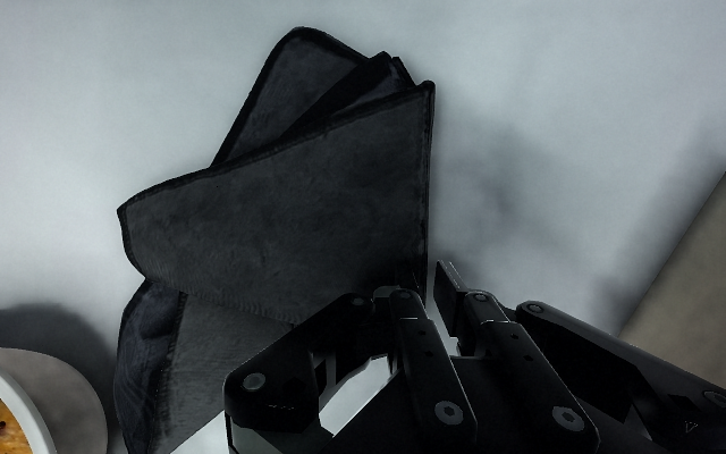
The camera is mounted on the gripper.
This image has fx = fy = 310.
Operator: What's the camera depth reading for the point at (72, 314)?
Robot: 198 mm
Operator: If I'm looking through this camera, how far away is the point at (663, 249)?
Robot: 185 mm
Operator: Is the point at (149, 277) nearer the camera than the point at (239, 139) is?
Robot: Yep
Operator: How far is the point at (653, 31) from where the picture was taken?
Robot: 190 mm
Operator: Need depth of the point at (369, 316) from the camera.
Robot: 113 mm
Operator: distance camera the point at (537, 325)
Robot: 110 mm
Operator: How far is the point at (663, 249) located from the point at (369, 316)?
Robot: 190 mm
